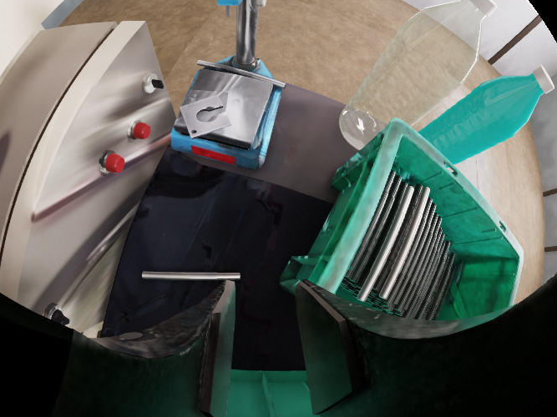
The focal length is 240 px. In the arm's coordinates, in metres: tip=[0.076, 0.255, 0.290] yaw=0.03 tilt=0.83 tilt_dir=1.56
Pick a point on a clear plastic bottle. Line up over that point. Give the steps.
Clear plastic bottle: pixel (435, 62)
Where the gripper would land: (246, 263)
Offset right in the image ≈ 0.170 m
Offset up in the image ≈ 0.179 m
Image right, in the arm's axes = (cos(yaw), sin(yaw)) = (cos(0.03), sin(0.03)) = (1.000, 0.030)
Image up, in the arm's axes = (-sin(yaw), cos(yaw)) = (-0.030, 1.000)
Move = offset right × image right + offset up × image up = 0.170 × (1.000, 0.030) + 0.179 × (-0.030, 1.000) = (0.165, 0.184) m
Goal = tip + move = (0.076, 0.255) + (0.165, 0.184) = (0.241, 0.439) m
Length of the move = √(0.165² + 0.184²) = 0.247 m
Lined up already (within 0.02 m)? 0.247 ≥ 0.02, so no
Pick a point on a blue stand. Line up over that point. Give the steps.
Blue stand: pixel (251, 123)
Where the gripper would land: (246, 263)
Offset right in the image ≈ 0.004 m
Offset up in the image ≈ 0.174 m
Image right, in the arm's axes = (cos(yaw), sin(yaw)) = (cos(0.03), sin(0.03)) = (1.000, 0.030)
Image up, in the arm's axes = (-sin(yaw), cos(yaw)) = (-0.030, 1.000)
Move = offset right × image right + offset up × image up = 0.004 × (1.000, 0.030) + 0.174 × (-0.030, 1.000) = (-0.001, 0.174) m
Goal = tip + move = (0.076, 0.255) + (-0.001, 0.174) = (0.075, 0.429) m
Length of the move = √((-0.001)² + 0.174²) = 0.174 m
Lined up already (within 0.02 m)? 0.174 ≥ 0.02, so no
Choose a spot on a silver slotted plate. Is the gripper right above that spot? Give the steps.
Silver slotted plate: pixel (213, 123)
Where the gripper would land: (246, 263)
Offset right in the image ≈ -0.044 m
Offset up in the image ≈ 0.170 m
Image right, in the arm's axes = (cos(yaw), sin(yaw)) = (cos(0.03), sin(0.03)) = (1.000, 0.030)
Image up, in the arm's axes = (-sin(yaw), cos(yaw)) = (-0.030, 1.000)
Move = offset right × image right + offset up × image up = -0.044 × (1.000, 0.030) + 0.170 × (-0.030, 1.000) = (-0.049, 0.169) m
Goal = tip + move = (0.076, 0.255) + (-0.049, 0.169) = (0.027, 0.424) m
Length of the move = √((-0.049)² + 0.169²) = 0.176 m
Lined up (within 0.02 m)? 0.176 ≥ 0.02, so no
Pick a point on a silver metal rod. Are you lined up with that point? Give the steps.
Silver metal rod: pixel (385, 294)
Where the gripper would land: (246, 263)
Offset right in the image ≈ 0.129 m
Offset up in the image ≈ -0.032 m
Image right, in the arm's axes = (cos(yaw), sin(yaw)) = (cos(0.03), sin(0.03)) = (1.000, 0.030)
Image up, in the arm's axes = (-sin(yaw), cos(yaw)) = (-0.030, 1.000)
Move = offset right × image right + offset up × image up = 0.129 × (1.000, 0.030) + (-0.032) × (-0.030, 1.000) = (0.130, -0.028) m
Goal = tip + move = (0.076, 0.255) + (0.130, -0.028) = (0.206, 0.227) m
Length of the move = √(0.130² + (-0.028)²) = 0.133 m
Lined up (within 0.02 m)? 0.133 ≥ 0.02, so no
